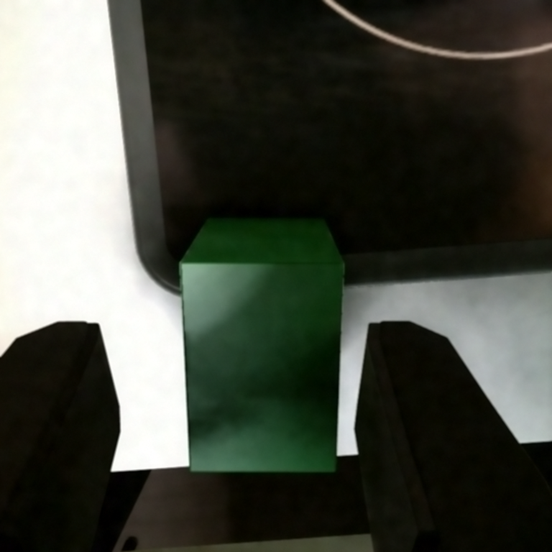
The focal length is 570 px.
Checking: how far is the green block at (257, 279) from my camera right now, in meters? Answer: Approx. 0.088 meters.
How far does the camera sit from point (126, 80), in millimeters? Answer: Approx. 122 millimeters.
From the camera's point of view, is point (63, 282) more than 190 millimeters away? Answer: No.
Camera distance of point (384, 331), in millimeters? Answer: Approx. 86 millimeters.
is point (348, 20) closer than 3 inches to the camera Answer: No.
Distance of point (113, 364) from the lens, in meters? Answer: Approx. 0.134 meters.
